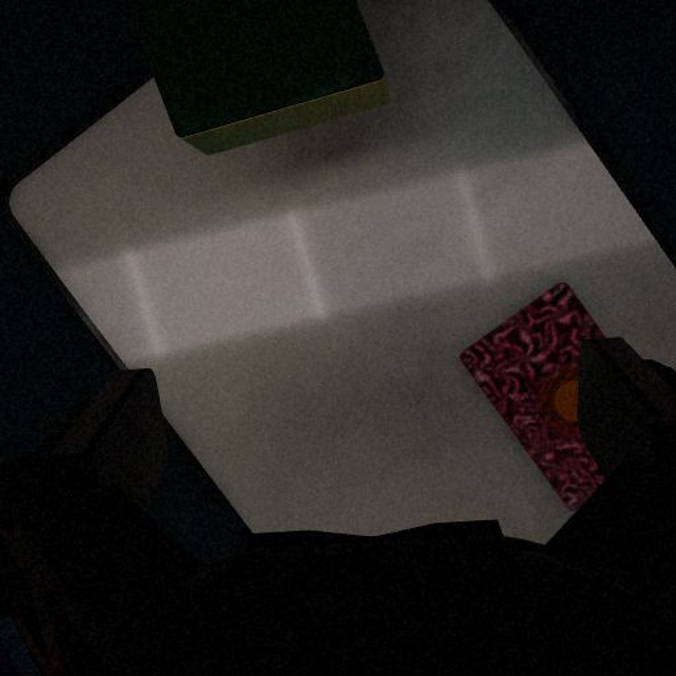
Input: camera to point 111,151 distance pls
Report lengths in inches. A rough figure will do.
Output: The camera is 13 inches from point 111,151.
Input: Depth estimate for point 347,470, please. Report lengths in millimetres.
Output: Approximately 332 millimetres.
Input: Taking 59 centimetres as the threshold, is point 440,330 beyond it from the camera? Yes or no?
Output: No
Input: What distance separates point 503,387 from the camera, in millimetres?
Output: It's 324 millimetres away.
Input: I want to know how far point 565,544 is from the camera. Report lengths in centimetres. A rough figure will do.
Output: Somewhere near 7 centimetres.
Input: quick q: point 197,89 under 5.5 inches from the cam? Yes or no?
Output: No
